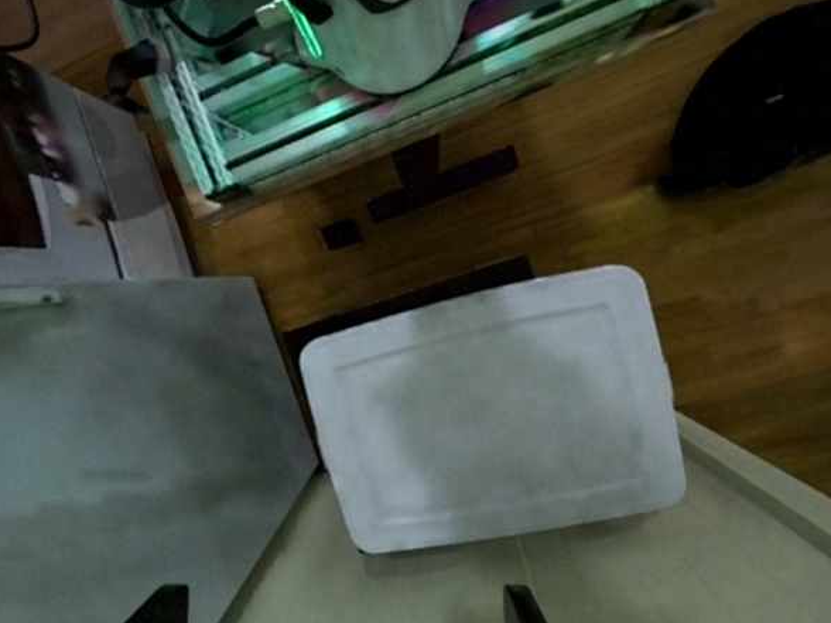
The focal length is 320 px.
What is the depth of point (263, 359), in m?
1.054
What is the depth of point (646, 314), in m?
0.498
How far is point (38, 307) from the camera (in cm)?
51.7
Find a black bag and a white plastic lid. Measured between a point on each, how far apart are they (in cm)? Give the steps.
Black bag: pixel (820, 86), depth ≈ 86.7 cm
White plastic lid: pixel (428, 458), depth ≈ 56.4 cm
Gap across the image ≈ 137.4 cm
Depth gap = 86.7 - 56.4 = 30.3 cm
Total distance = √(gap across the image² + depth gap²) = √(137.4² + 30.3²) = 140.7 cm
